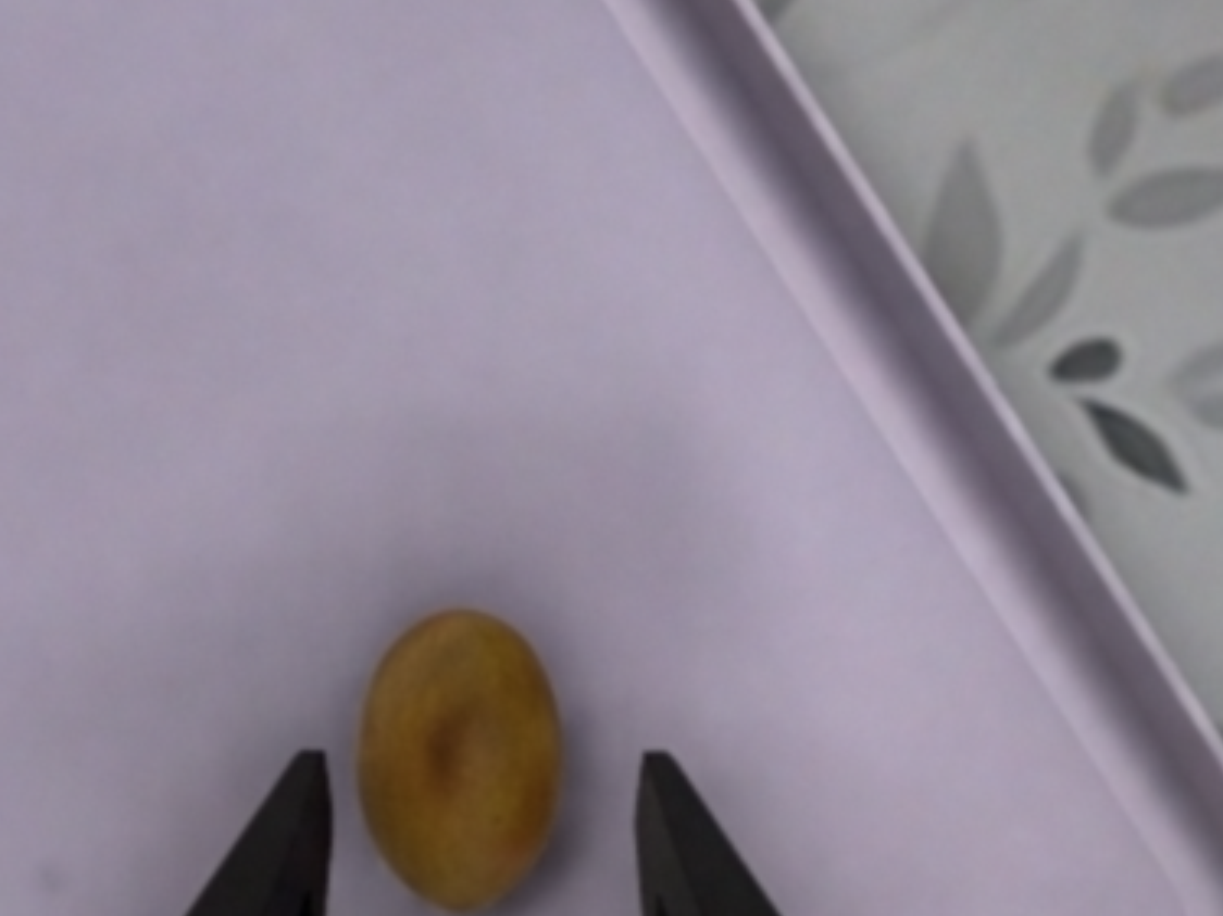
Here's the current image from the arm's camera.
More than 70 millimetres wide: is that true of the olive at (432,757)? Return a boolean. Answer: false
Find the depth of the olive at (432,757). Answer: approx. 12 centimetres
